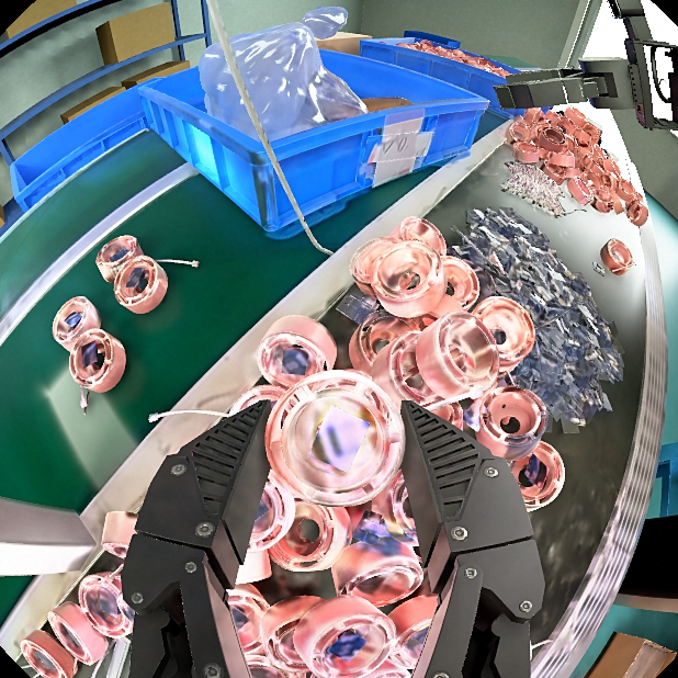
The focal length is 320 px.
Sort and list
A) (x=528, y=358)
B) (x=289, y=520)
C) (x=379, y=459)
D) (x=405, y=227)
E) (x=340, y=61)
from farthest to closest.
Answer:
(x=340, y=61)
(x=405, y=227)
(x=528, y=358)
(x=289, y=520)
(x=379, y=459)

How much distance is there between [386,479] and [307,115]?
0.395m

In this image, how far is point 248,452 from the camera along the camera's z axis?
0.098 metres

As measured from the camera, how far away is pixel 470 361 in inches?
8.07

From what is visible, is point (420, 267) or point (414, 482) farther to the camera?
point (420, 267)

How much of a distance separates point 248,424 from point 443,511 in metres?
0.076

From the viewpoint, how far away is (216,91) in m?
0.288

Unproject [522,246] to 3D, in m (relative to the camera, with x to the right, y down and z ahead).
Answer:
(0.218, -0.111, 0.321)

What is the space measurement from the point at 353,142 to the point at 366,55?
2.472 ft

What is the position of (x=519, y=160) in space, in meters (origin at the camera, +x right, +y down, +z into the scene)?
(0.351, -0.350, 0.480)

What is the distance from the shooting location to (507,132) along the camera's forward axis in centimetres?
49.7

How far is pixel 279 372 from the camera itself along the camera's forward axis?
23.6cm

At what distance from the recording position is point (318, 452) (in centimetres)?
12.0

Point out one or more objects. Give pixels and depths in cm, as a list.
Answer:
- pink housing (321, 630): 11.4 cm
- pink round component (373, 456): 12.7 cm

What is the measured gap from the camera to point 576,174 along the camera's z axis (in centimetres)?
45.5

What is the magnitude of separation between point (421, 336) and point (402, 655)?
21.4 cm

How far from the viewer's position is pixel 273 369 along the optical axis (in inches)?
9.15
